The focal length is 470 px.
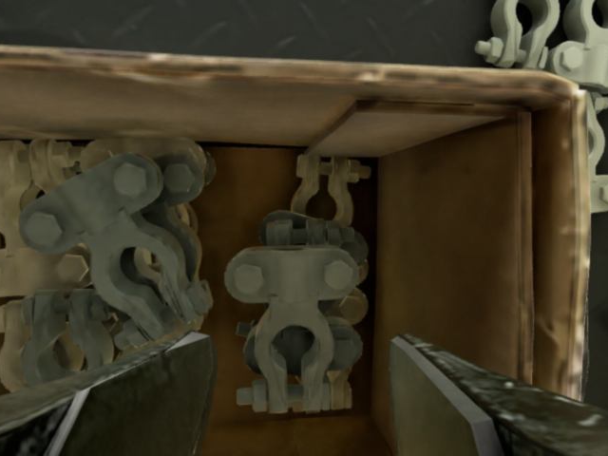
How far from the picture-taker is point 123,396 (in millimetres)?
61

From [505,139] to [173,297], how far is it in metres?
0.12

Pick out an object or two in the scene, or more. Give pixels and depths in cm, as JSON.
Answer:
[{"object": "battery terminal clamp", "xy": [512, 44], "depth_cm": 22.0}]

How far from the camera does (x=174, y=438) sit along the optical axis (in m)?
0.08

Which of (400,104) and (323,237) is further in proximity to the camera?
(323,237)

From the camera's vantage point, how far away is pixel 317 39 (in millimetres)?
226

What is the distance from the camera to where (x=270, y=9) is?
0.22 meters

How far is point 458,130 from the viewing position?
0.12 meters

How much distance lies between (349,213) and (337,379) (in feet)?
0.26

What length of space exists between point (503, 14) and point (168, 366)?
8.73 inches

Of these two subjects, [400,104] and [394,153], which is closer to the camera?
[400,104]

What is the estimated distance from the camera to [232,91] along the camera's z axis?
9.5 cm

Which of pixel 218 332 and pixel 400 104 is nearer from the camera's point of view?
pixel 400 104

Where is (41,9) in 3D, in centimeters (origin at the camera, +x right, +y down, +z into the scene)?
(-11.7, -9.7, 21.4)

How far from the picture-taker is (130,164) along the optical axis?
0.15 meters

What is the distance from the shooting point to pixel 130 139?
0.609 ft

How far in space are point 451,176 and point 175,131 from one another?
0.12 metres

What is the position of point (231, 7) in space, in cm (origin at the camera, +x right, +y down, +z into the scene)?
(-3.4, -10.3, 22.1)
